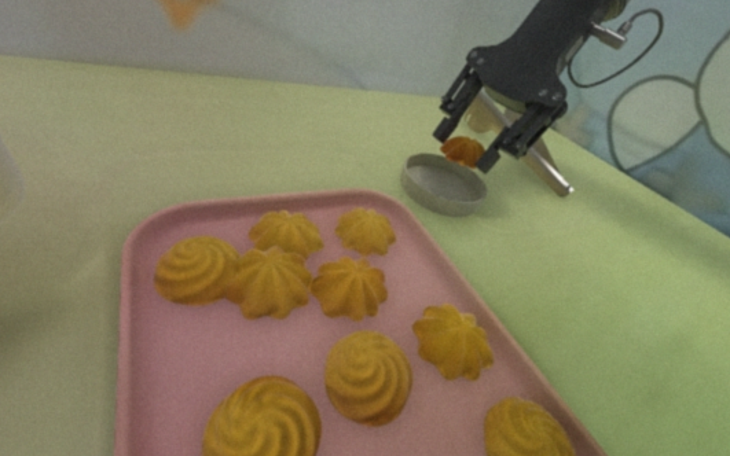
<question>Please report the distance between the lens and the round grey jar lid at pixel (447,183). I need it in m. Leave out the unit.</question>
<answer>0.310</answer>
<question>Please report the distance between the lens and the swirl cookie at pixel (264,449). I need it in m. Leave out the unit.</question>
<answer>0.117</answer>
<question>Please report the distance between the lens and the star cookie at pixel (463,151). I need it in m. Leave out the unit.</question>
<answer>0.261</answer>
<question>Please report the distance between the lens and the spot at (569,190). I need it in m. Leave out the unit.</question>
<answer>0.341</answer>
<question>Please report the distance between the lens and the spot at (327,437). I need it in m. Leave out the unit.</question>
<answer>0.135</answer>
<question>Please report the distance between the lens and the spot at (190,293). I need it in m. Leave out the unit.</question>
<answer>0.160</answer>
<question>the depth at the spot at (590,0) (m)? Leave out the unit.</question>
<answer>0.214</answer>
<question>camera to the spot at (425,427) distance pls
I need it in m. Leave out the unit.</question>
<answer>0.144</answer>
